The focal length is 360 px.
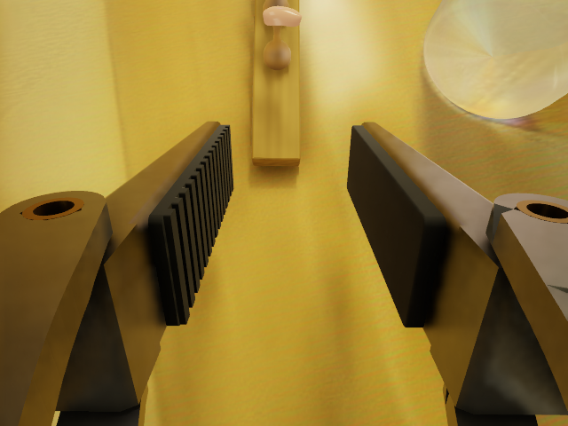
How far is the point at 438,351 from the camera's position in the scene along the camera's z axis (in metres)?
0.053

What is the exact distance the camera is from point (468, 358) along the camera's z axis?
45 millimetres

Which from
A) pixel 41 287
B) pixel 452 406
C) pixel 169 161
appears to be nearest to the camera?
pixel 41 287

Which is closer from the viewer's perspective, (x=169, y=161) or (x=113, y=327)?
(x=113, y=327)

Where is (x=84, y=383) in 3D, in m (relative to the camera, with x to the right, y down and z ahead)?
(-0.025, 0.021, 0.045)

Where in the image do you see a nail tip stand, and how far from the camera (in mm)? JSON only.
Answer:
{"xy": [275, 14], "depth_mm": 116}

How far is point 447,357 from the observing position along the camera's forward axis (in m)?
0.050

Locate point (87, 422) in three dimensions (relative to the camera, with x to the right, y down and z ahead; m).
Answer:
(-0.025, 0.027, 0.046)

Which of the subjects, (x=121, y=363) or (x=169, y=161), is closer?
(x=121, y=363)

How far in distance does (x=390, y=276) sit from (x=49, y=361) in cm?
5.6

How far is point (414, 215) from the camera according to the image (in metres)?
0.055

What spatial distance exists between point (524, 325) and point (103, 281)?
0.047 meters

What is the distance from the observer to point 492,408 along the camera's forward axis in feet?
0.152

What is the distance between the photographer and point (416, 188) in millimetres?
61

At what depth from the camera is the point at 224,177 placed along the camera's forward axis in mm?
98

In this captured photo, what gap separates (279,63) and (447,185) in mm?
95

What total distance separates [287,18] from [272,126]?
3.6 centimetres

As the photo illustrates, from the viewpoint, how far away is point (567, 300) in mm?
27
